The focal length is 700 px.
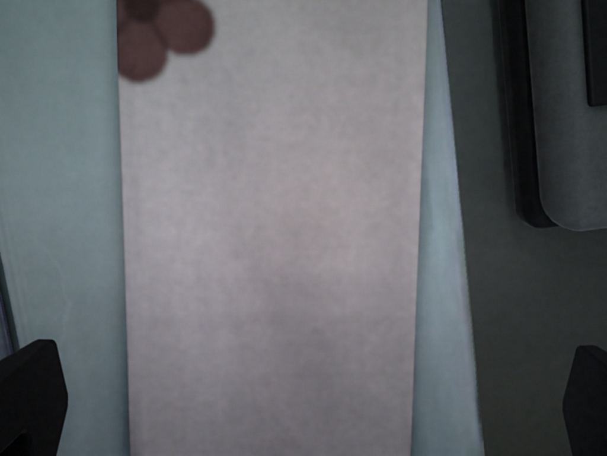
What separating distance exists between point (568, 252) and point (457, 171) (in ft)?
2.811

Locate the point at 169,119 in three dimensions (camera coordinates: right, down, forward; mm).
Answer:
(-29, -23, 151)

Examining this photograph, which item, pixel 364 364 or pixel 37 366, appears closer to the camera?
pixel 37 366

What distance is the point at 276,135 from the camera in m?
0.152

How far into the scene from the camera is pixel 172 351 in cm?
15.9

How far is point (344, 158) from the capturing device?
0.153 metres

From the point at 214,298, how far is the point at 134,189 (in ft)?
0.098

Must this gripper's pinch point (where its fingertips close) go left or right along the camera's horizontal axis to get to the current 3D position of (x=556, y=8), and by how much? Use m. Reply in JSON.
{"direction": "right", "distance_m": 0.259}

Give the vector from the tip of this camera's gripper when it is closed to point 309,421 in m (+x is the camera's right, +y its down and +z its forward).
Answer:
(0.000, 0.021, 0.047)

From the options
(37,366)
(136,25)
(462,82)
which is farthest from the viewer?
(462,82)

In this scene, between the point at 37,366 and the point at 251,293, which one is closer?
the point at 37,366

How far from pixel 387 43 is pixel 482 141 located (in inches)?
32.14

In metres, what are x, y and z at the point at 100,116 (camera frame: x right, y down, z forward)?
(-0.045, -0.025, 0.154)

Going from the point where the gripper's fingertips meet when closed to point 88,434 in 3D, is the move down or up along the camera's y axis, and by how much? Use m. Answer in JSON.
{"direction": "down", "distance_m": 0.025}

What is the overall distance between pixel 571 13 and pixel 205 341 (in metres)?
0.677

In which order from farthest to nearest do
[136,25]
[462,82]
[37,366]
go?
[462,82] → [136,25] → [37,366]

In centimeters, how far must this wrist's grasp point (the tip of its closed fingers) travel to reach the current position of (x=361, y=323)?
4.5

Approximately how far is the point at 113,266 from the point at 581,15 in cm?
68.2

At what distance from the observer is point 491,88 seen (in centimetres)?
92.0

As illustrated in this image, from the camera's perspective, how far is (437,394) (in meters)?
0.167

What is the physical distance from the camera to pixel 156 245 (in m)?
0.155

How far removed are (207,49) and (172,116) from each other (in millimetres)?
16

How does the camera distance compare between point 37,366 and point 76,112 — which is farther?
point 76,112

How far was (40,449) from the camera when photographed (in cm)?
10.7

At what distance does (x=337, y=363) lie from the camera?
161 mm

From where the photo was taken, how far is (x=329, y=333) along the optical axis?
0.159 m

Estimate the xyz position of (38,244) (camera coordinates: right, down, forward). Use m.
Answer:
(-0.060, 0.004, 0.159)
